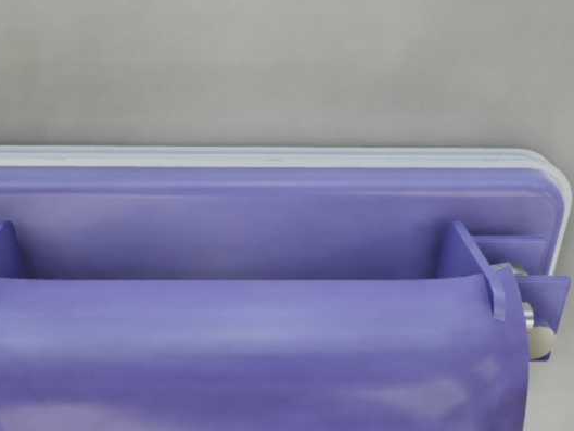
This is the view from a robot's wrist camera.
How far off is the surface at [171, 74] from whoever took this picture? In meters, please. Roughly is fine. Close to 0.10 meters.
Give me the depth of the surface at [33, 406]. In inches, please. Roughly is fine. 3 inches or so.
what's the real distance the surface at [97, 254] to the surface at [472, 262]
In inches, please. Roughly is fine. It's about 2 inches.
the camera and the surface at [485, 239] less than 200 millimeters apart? Yes.
